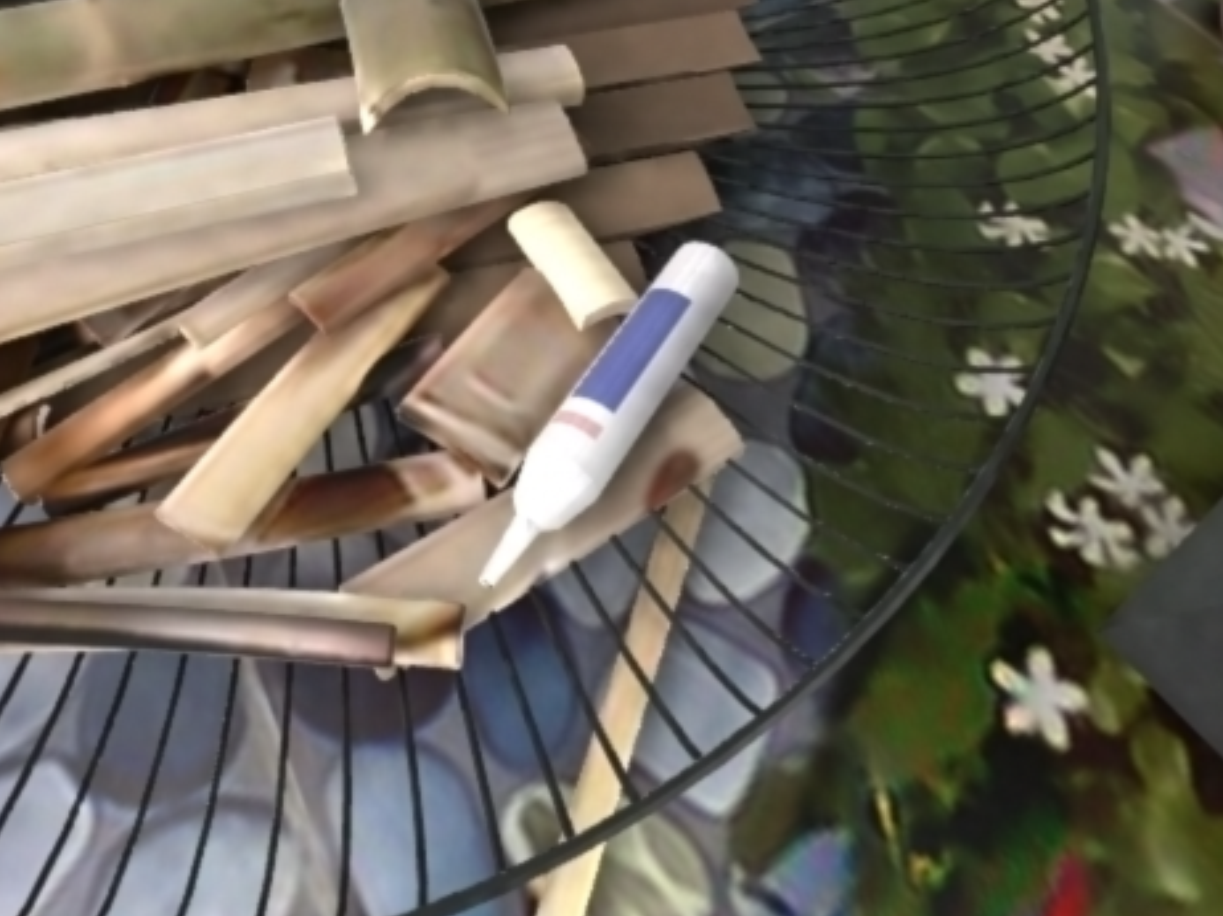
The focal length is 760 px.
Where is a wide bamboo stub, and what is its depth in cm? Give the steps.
Pixel: (414, 1)
Edge pixels: (350, 50), (486, 25)
Apparent size = √((486 - 350)² + (50 - 25)²) = 138 px
Actual size ≈ 3.8 cm
Distance from the camera = focal length · actual size / apparent size = 760 · 3.8 / 138 = 20.9 cm
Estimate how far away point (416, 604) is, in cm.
15.2
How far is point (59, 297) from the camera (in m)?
0.171
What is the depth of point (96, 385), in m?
0.187
